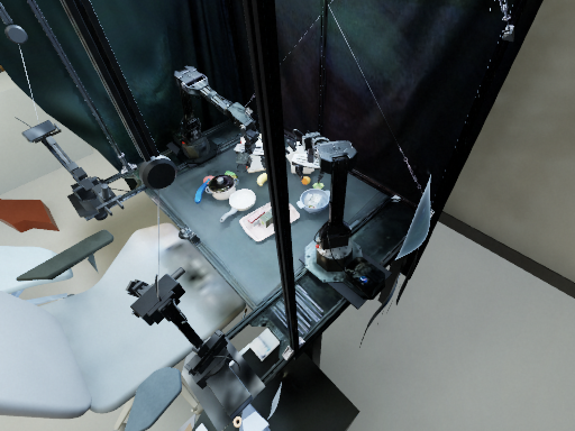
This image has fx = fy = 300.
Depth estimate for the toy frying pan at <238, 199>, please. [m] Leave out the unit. 1.35
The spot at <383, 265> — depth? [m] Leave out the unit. 1.06
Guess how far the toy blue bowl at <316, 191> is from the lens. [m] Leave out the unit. 1.30
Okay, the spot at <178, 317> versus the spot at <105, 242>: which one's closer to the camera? spot at <178, 317>
